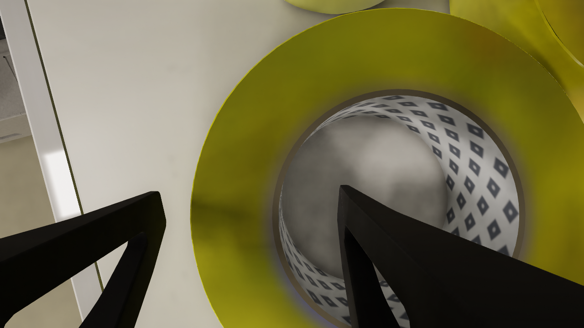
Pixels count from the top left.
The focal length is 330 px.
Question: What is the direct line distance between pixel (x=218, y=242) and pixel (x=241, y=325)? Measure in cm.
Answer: 2.7 cm

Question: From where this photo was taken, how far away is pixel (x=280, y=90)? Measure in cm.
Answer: 10.3 cm

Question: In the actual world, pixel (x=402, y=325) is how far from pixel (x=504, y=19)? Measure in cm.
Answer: 11.4 cm

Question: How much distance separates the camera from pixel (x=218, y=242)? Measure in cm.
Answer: 10.3 cm

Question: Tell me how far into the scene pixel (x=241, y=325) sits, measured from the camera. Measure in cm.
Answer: 10.4 cm

